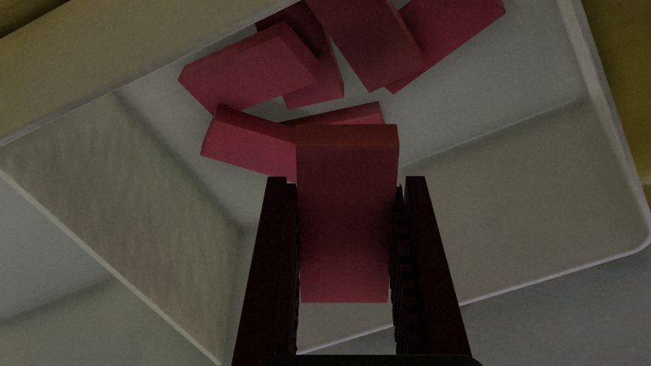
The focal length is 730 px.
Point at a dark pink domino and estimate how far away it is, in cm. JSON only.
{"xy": [378, 23], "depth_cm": 21.7}
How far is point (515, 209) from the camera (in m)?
0.24
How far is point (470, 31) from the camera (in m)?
0.23
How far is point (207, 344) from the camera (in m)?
0.25
